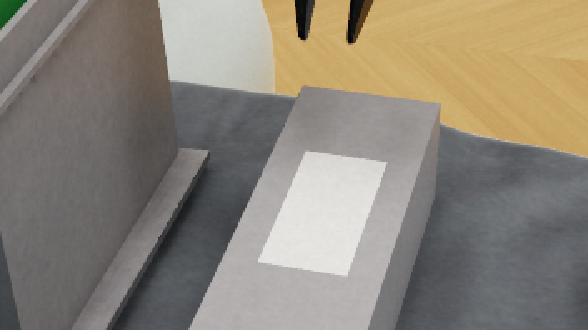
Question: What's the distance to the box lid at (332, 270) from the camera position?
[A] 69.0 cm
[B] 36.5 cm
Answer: A

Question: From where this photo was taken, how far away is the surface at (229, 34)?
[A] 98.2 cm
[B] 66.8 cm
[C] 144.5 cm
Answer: C

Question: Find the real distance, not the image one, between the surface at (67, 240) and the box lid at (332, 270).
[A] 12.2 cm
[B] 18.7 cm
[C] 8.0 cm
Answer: A

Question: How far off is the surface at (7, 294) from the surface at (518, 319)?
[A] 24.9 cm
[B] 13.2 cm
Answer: A

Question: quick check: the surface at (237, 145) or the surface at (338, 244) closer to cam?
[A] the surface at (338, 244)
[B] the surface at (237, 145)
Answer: A

